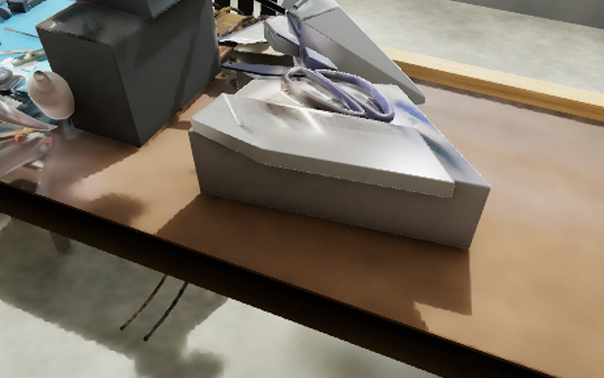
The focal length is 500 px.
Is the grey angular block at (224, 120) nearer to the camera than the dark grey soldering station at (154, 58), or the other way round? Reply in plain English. Looking at the dark grey soldering station at (154, 58) and the grey angular block at (224, 120), what sits nearer the lens is the grey angular block.
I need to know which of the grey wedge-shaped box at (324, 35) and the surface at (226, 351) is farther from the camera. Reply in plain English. Comparing how far the grey wedge-shaped box at (324, 35) and the surface at (226, 351) are from the camera, the farther is the surface at (226, 351).
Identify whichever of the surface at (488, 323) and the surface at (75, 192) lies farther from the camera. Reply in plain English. Of the pair the surface at (488, 323) and the surface at (75, 192), the one farther out is the surface at (75, 192).
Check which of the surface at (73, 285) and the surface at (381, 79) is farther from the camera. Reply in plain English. Of the surface at (73, 285) and the surface at (381, 79), the more distant from the viewpoint is the surface at (73, 285).
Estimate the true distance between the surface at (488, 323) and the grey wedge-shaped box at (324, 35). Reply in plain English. The real-world distance between the surface at (488, 323) and the grey wedge-shaped box at (324, 35) is approximately 14 in.
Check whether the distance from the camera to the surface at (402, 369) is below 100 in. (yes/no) Yes.
